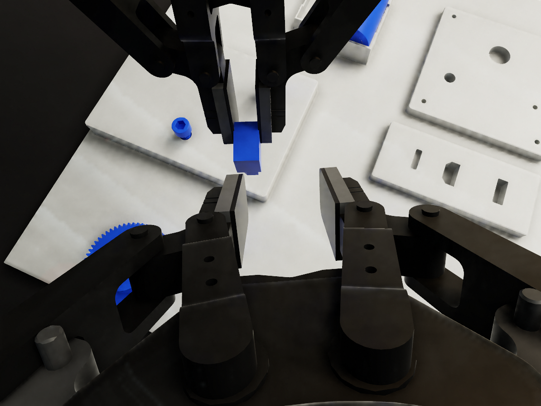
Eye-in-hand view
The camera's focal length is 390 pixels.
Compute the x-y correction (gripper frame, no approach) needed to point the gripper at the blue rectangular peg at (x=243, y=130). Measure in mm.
left 18, then up 17
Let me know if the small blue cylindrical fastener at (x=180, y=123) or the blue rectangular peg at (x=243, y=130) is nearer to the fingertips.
blue rectangular peg
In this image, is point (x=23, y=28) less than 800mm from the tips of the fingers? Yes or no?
Yes.
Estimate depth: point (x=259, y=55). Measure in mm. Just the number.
158
